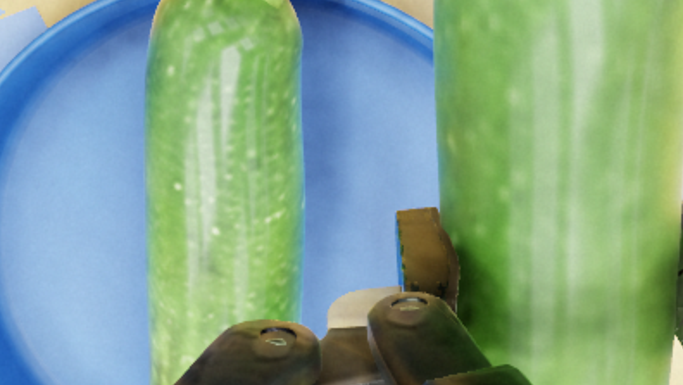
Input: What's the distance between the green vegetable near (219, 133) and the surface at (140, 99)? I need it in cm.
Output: The distance from the green vegetable near (219, 133) to the surface at (140, 99) is 6.1cm.
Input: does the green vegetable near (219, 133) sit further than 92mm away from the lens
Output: Yep.
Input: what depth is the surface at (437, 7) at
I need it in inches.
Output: The surface at (437, 7) has a depth from the camera of 5.7in.
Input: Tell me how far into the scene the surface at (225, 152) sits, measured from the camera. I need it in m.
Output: The surface at (225, 152) has a depth from the camera of 0.228m.
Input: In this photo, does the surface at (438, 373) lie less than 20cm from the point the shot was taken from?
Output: Yep.
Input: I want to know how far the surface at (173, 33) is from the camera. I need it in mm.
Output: The camera sees the surface at (173, 33) at a depth of 222mm.
